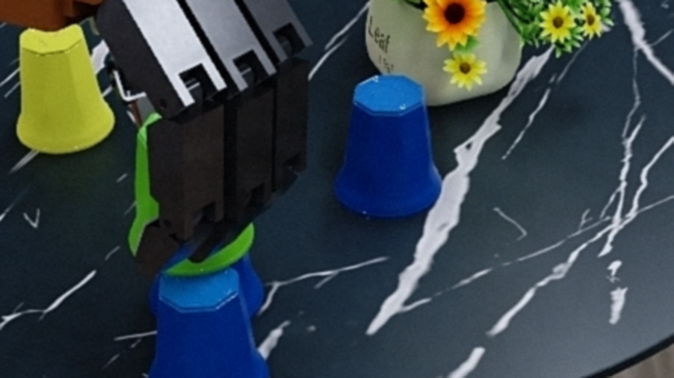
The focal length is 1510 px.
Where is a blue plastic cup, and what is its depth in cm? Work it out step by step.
Position in the image: (402, 170)
Edge pixels: (388, 75), (388, 219)
Size in pixels = 219 - 75 = 144 px
Actual size ≈ 9.7 cm
Distance = focal length * actual size / size in pixels = 1510 * 9.7 / 144 = 101.7 cm
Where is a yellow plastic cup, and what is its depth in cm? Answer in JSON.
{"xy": [65, 108], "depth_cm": 110.6}
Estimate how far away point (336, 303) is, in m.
0.969
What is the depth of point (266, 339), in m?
0.949
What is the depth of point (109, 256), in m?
1.025
